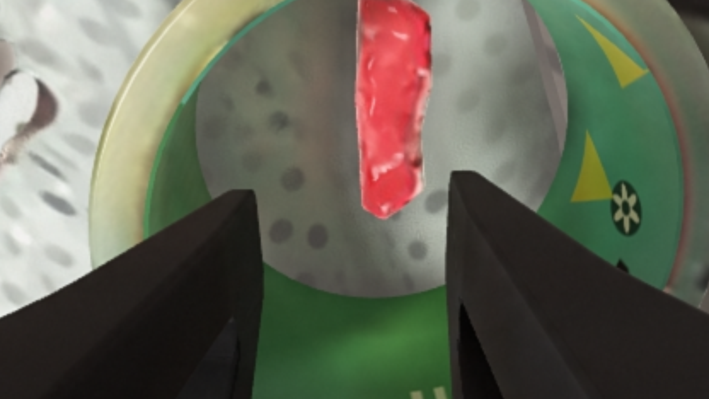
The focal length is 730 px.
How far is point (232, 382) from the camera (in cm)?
7.1
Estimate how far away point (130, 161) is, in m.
0.093
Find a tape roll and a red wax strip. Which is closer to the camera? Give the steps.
Tape roll: pixel (624, 104), depth ~ 11.6 cm
Red wax strip: pixel (394, 144), depth ~ 14.0 cm
Comparison: 11.6 < 14.0
Closer to the camera: tape roll
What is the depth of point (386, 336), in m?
0.142
